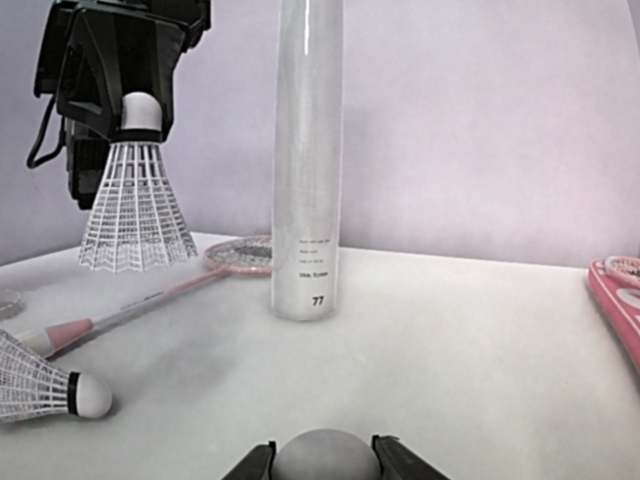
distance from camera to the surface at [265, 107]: 24.7 inches
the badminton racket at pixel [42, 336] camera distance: 6.8 inches
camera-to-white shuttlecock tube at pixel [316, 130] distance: 10.5 inches
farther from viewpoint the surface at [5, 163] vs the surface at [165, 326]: the surface at [5, 163]
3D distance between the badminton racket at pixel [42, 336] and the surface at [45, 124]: 6.0 inches
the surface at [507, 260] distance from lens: 22.0 inches
